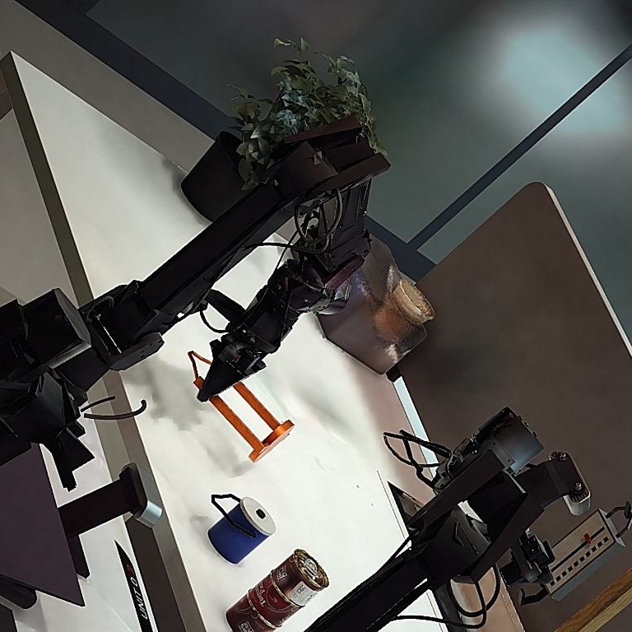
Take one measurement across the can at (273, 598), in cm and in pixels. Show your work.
Physical size ~ 5.2 cm
Edge pixels: (259, 582), (289, 617)
Size in the image = sqrt((289 - 259)**2 + (617 - 582)**2) = 46 px
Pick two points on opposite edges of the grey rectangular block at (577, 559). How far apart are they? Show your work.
Physical size ~ 5.4 cm
Edge pixels: (561, 539), (590, 575)
Size in the image = sqrt((590 - 561)**2 + (575 - 539)**2) = 46 px
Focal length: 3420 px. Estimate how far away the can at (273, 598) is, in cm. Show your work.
Depth = focal length * physical size / size in the image = 3420 * 5.2 / 46 = 386.6 cm
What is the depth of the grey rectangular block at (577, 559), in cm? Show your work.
Depth = focal length * physical size / size in the image = 3420 * 5.4 / 46 = 401.5 cm
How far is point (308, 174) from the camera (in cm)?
376.6
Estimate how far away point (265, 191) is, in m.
3.789
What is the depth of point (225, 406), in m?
4.096
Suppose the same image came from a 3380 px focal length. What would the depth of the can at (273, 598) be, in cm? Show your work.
Depth = focal length * physical size / size in the image = 3380 * 5.2 / 46 = 382.1 cm
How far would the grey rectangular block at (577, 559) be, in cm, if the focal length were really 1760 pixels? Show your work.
Depth = focal length * physical size / size in the image = 1760 * 5.4 / 46 = 206.6 cm
